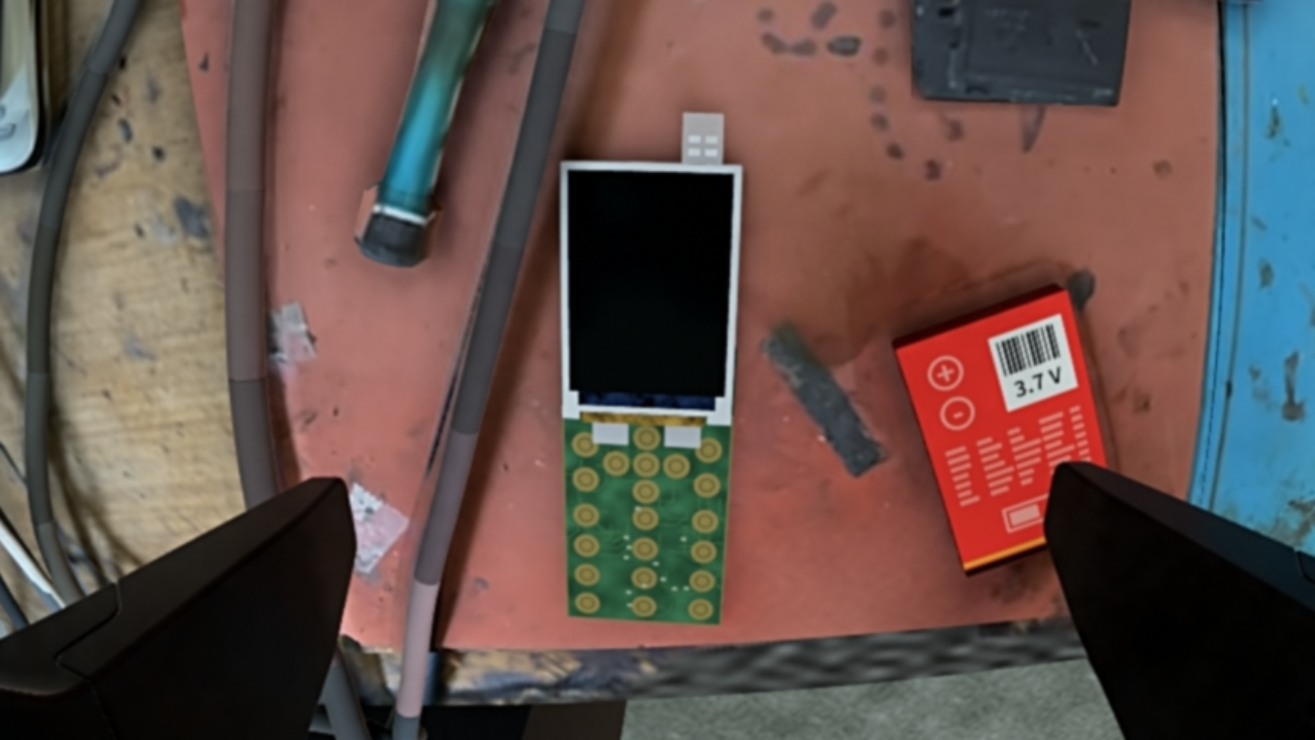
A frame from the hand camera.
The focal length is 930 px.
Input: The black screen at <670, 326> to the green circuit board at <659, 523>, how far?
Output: 1.6in
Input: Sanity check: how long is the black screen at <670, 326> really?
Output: 1.8in
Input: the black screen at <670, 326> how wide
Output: 1.3in
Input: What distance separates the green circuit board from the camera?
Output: 7.3in
